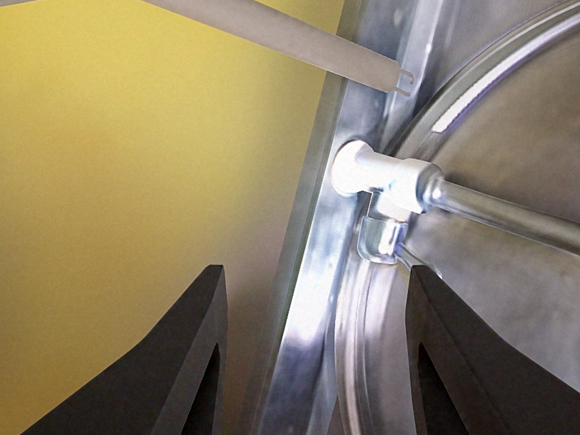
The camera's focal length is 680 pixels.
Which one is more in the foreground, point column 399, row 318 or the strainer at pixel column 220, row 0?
The strainer at pixel column 220, row 0

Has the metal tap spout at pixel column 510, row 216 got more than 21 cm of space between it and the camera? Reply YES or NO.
YES

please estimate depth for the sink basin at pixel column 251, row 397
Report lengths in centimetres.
50.3 cm

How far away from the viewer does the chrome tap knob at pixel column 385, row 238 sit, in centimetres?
46.0 cm

